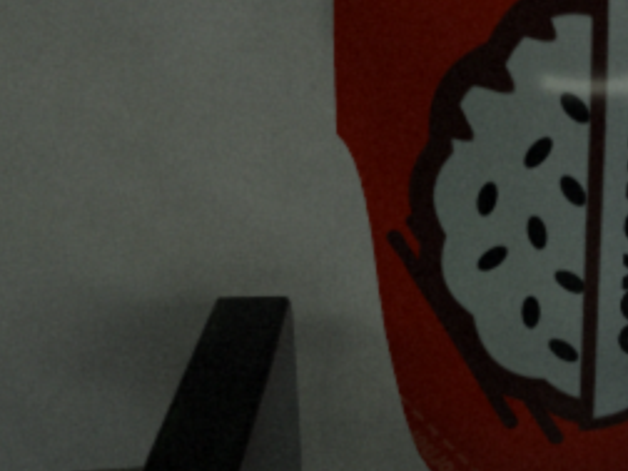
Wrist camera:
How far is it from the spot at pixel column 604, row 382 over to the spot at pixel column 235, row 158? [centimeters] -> They're about 4.5 centimeters apart.
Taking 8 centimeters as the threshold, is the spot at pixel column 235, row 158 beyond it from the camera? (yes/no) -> Yes
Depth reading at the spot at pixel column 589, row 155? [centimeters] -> Its depth is about 12.0 centimeters.
